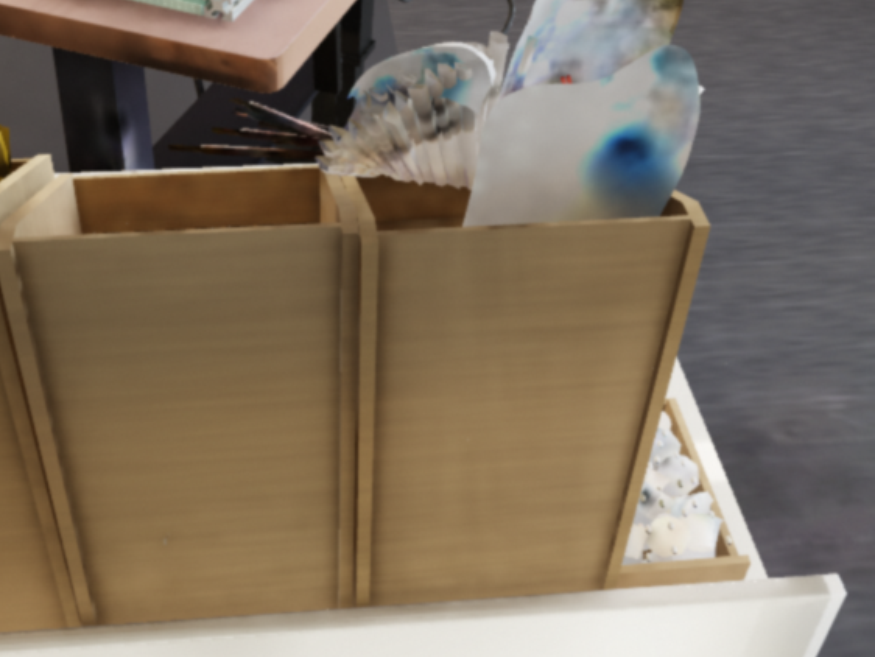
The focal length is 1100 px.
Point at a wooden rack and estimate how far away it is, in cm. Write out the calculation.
Position in the image: (229, 276)
Edges: (28, 401), (356, 390)
Apparent span = √((356 − 28)² + (401 − 390)²) = 328 px
Real span ≈ 16.4 cm
Distance from the camera = focal length × real span ÷ apparent span = 1100 × 16.4 ÷ 328 = 55.0 cm
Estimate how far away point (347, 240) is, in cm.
50.8
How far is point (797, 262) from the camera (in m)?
2.415
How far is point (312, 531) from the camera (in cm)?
64.5
